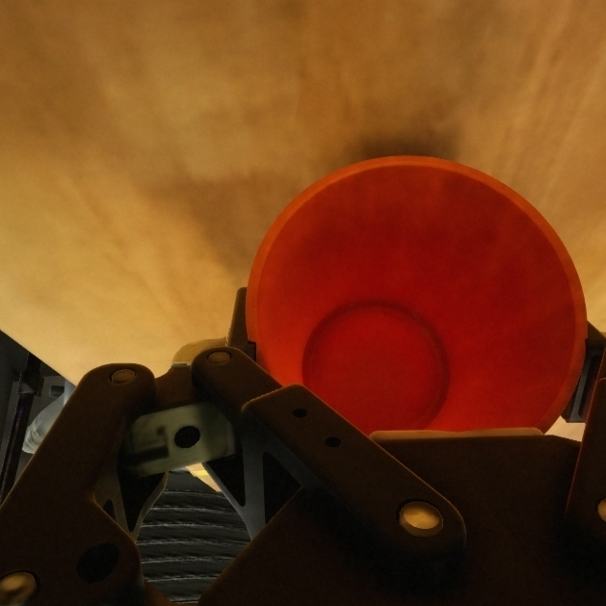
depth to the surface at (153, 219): 18.8 cm
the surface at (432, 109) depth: 15.1 cm
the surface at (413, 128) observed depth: 15.7 cm
